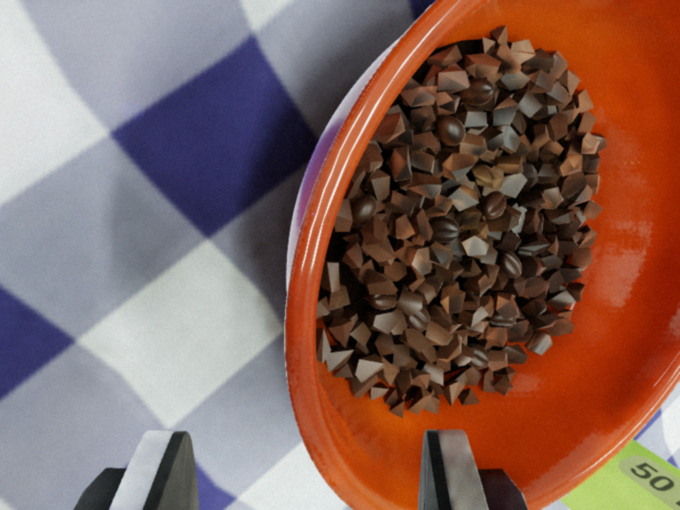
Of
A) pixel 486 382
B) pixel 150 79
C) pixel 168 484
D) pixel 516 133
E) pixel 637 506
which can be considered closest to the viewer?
pixel 168 484

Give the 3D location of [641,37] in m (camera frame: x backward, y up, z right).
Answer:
(-0.178, 0.062, 0.085)

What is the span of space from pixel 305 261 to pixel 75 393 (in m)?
0.087

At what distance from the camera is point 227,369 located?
188 mm

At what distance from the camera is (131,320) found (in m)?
0.168

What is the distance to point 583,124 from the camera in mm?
207

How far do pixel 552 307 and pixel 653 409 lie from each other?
1.86 inches

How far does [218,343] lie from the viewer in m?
0.184

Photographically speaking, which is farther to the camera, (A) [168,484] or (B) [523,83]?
(B) [523,83]

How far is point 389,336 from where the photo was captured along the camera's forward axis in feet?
0.636

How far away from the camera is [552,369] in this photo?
0.736ft

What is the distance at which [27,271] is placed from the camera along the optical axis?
0.494ft

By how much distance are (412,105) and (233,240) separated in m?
0.061

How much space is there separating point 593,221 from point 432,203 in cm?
8.3

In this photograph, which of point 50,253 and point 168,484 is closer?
point 168,484

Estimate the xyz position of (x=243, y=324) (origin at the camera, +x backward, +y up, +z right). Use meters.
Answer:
(-0.186, -0.021, -0.028)

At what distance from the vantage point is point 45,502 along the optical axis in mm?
174

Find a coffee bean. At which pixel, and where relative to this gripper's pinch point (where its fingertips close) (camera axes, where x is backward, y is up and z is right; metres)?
(494,211), offset (-0.079, 0.048, 0.052)
